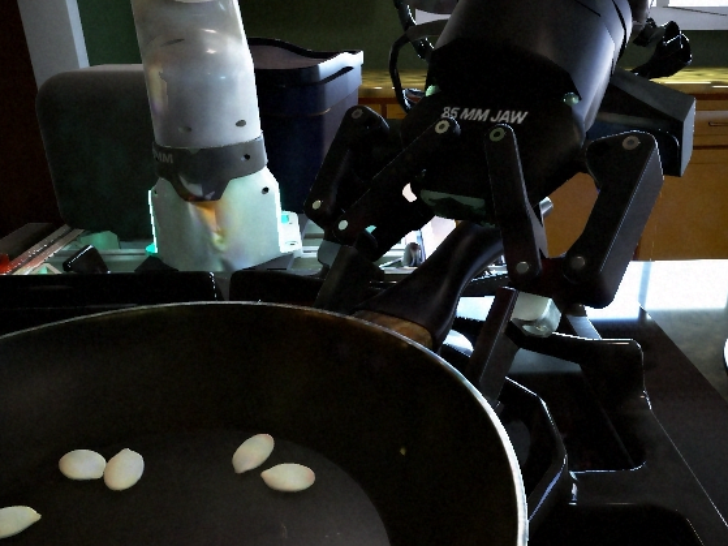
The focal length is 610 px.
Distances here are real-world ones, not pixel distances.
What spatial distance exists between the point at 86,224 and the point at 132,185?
0.089 m

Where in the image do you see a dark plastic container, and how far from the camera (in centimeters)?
(301, 71), 78.8 centimeters

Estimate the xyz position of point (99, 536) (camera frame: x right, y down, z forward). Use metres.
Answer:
(-0.077, 0.077, 0.186)

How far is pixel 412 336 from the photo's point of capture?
0.222 meters

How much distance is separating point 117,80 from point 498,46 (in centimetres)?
69.2

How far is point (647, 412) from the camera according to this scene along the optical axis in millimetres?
279

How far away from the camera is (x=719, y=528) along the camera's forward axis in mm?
213

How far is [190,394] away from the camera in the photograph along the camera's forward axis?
23.8 cm

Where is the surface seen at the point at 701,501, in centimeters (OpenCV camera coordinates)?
(12.9, 8.7, 22.6)

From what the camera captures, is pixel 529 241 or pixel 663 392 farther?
pixel 663 392

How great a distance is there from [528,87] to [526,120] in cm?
1.4

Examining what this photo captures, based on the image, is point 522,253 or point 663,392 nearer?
point 522,253

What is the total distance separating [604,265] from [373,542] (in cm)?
11.2

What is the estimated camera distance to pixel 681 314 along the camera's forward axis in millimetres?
431

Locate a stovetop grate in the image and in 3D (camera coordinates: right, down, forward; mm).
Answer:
[610, 365], at (118, 44, 287)

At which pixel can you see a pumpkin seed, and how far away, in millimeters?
(297,478), 200 millimeters

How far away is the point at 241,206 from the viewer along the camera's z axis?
0.684 m

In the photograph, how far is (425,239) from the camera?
78.7 cm

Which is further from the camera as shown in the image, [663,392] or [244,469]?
[663,392]

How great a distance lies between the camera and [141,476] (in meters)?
0.210
